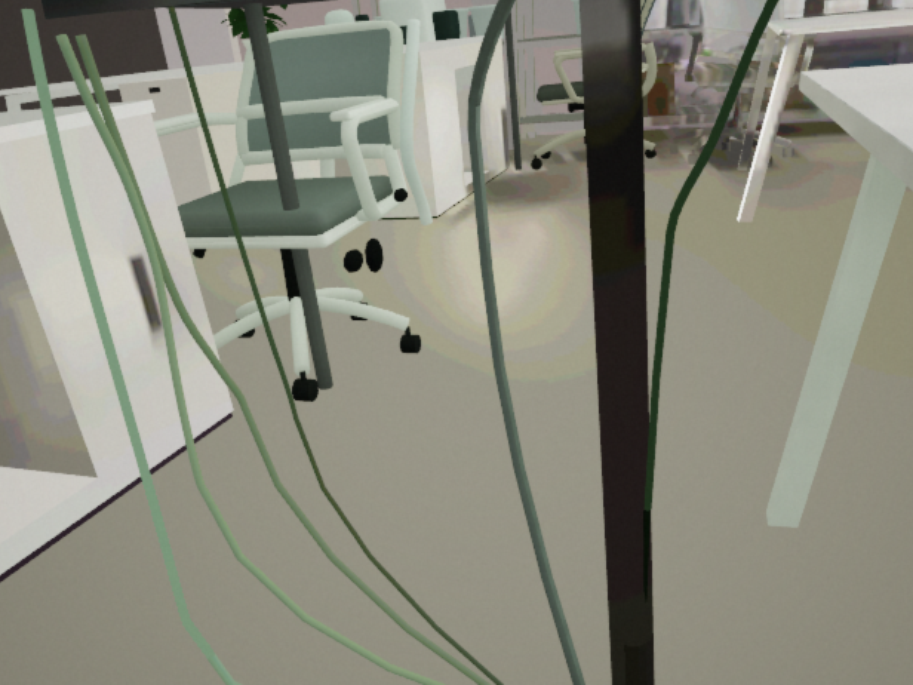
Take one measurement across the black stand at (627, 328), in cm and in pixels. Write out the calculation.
True span ≈ 3.6 cm
Endpoints: (594, 329), (647, 328)
Span in the image = √((647 - 594)² + (329 - 328)²) = 53 px
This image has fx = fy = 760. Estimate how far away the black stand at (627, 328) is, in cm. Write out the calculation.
Depth = focal length · true span / span in the image = 760 · 3.6 / 53 = 51.6 cm
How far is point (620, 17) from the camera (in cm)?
43.8
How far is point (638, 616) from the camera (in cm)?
60.3
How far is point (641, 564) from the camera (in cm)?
58.5
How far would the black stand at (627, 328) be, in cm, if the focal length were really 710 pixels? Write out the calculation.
Depth = focal length · true span / span in the image = 710 · 3.6 / 53 = 48.2 cm
